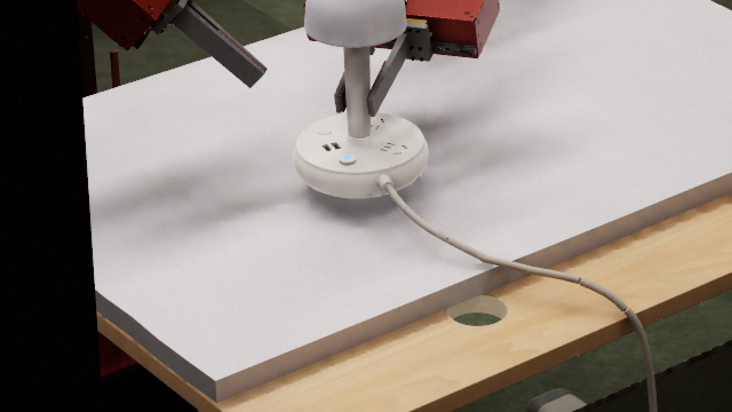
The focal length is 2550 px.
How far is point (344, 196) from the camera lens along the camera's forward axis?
2.222 m

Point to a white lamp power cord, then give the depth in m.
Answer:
(436, 232), 2.164 m

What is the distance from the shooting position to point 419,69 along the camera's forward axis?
2.499 m

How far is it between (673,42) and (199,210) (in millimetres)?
560

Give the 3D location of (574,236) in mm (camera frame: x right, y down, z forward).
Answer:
(180, 26, 2202)

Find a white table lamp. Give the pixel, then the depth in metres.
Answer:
(375, 147), 2.245 metres

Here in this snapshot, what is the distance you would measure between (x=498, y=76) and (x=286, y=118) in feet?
0.723

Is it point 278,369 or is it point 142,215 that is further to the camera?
point 142,215

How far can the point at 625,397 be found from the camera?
7.881 feet

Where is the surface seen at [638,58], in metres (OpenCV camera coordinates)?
(0.269, -0.145, 2.509)

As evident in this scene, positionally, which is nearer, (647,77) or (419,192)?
(419,192)

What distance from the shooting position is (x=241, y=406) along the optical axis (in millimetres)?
2018

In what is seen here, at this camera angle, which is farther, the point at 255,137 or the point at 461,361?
the point at 255,137

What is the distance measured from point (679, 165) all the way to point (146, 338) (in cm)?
53.5

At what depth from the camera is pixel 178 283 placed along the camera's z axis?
214.7cm

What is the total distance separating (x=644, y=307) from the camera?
2138 mm

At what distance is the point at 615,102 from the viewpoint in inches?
95.53

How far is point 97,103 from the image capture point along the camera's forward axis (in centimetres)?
244.5

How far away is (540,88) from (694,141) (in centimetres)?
17.9
